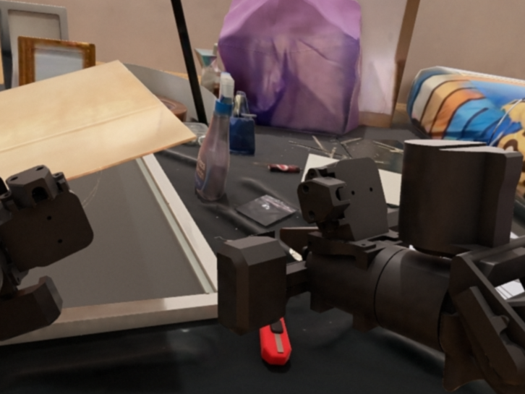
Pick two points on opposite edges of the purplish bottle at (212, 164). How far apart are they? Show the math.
Real size ≈ 14.2 cm
Edge pixels: (207, 200), (220, 116)
Size in pixels = sqrt((220 - 207)^2 + (200 - 116)^2) = 85 px
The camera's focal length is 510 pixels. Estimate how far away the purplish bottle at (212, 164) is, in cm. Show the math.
Distance from the camera = focal length * real size / size in pixels = 510 * 14.2 / 85 = 85.2 cm
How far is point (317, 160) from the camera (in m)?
1.17
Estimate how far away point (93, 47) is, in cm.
105.3
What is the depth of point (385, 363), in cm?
58.0
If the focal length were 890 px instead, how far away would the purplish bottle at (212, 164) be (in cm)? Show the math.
Distance from the camera = focal length * real size / size in pixels = 890 * 14.2 / 85 = 148.7 cm
